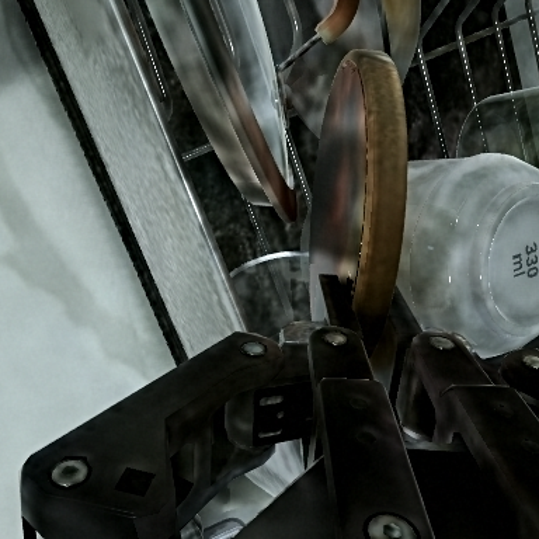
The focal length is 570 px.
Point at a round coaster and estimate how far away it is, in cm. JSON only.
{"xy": [368, 236], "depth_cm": 13.5}
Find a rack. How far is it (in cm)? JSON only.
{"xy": [205, 292], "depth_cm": 19.1}
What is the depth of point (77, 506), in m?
0.079
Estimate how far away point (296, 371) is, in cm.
12.1
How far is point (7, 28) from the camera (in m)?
0.258
